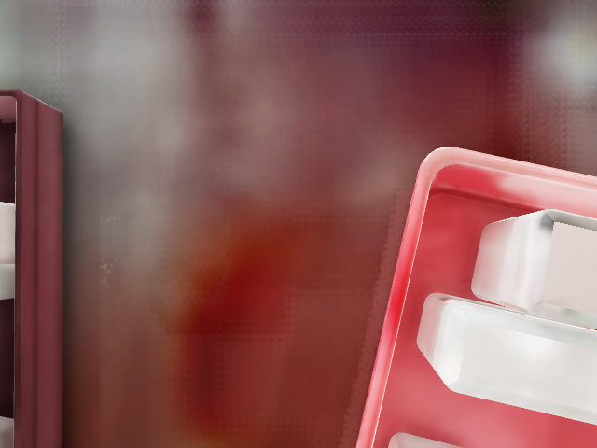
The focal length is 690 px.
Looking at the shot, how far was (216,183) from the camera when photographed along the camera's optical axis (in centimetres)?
25.6

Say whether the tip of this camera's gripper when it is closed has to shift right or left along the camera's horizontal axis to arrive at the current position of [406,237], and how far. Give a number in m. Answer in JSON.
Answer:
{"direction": "right", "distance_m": 0.110}

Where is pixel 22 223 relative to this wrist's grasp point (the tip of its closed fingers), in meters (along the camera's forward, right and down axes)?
(0.070, -0.010, -0.006)

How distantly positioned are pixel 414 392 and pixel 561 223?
0.099 meters

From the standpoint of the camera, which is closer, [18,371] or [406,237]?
[406,237]

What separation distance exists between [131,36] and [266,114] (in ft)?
0.195

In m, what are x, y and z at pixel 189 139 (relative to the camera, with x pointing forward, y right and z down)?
(0.258, -0.041, -0.031)

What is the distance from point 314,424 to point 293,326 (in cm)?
3.6

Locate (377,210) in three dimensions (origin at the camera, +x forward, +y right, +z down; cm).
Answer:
(25.1, 2.9, -0.5)

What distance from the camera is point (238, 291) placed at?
254 mm

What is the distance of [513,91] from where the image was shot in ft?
0.819

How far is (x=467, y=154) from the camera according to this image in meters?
0.194

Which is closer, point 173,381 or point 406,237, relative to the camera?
point 406,237

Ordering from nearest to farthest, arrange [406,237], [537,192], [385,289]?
[406,237] < [537,192] < [385,289]

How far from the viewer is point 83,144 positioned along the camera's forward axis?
0.261 meters

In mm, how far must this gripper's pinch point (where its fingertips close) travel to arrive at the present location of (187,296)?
109

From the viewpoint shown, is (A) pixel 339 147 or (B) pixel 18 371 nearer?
(B) pixel 18 371

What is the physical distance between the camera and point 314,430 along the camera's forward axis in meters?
0.249

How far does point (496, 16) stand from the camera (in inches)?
9.89

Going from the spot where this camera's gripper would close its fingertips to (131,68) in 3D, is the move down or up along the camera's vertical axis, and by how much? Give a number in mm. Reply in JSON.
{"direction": "up", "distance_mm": 65}

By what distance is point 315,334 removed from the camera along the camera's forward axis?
25.1cm

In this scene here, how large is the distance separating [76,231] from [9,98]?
0.055 m

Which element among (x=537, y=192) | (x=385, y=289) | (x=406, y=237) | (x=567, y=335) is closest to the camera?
(x=567, y=335)

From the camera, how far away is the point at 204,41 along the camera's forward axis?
10.19 inches

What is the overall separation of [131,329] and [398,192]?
0.111 m

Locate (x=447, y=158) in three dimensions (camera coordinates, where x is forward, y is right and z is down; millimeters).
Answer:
(194, 42, -18)

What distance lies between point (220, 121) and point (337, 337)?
0.090 metres
